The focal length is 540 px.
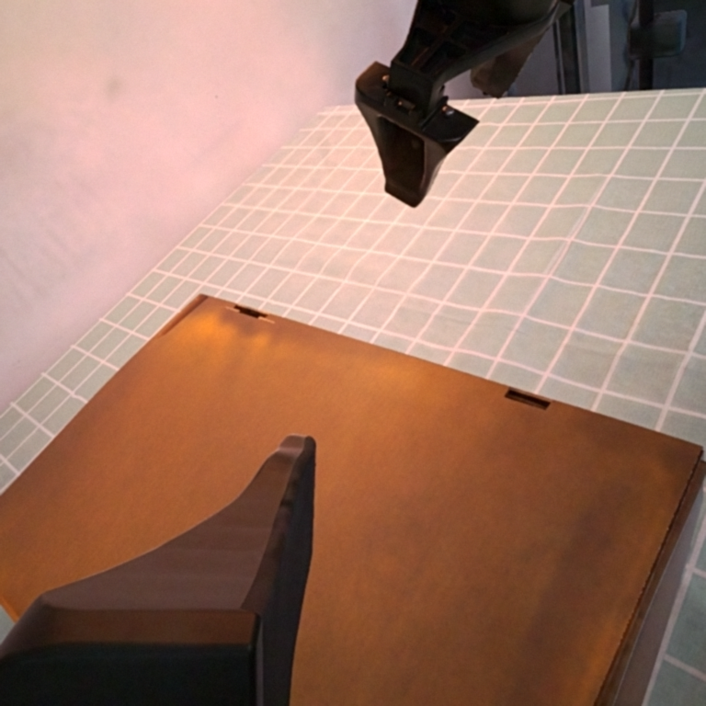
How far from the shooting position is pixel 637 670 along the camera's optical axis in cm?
17.9

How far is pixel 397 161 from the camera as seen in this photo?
27.7cm

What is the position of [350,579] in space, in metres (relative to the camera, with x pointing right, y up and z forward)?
(-0.001, -0.088, 0.211)

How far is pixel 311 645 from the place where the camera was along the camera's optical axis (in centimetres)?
20.1

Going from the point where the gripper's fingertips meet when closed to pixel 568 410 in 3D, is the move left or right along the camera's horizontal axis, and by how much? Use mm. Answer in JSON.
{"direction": "right", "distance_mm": 48}

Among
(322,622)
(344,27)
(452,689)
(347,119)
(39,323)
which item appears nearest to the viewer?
(452,689)

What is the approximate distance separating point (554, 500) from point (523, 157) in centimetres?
47.6

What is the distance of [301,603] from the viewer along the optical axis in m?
0.098

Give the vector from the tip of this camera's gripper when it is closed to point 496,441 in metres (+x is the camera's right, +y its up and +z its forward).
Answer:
(0.019, -0.009, 0.109)

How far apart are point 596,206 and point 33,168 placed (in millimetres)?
595

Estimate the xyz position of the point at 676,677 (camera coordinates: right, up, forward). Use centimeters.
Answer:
(15.4, -15.4, 25.8)

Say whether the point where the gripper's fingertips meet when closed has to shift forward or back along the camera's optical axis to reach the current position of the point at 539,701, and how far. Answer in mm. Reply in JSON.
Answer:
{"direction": "forward", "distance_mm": 46}

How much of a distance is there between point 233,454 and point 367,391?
3.01 inches

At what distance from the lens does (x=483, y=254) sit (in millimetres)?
505

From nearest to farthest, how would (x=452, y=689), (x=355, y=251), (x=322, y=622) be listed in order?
(x=452, y=689) < (x=322, y=622) < (x=355, y=251)

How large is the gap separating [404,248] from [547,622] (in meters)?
0.426

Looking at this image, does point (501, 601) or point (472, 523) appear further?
point (472, 523)

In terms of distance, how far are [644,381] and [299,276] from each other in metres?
0.358

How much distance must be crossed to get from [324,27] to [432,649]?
919 mm

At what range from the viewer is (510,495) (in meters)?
0.210

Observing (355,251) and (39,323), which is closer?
(355,251)

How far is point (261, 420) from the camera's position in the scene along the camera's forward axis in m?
0.287

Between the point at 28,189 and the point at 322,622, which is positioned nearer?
the point at 322,622

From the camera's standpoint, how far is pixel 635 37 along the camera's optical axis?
743mm

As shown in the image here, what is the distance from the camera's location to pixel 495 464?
8.68 inches

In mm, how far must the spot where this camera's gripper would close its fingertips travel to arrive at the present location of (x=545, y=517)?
92

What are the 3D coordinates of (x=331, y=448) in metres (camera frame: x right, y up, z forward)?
(-0.010, -0.045, 0.258)
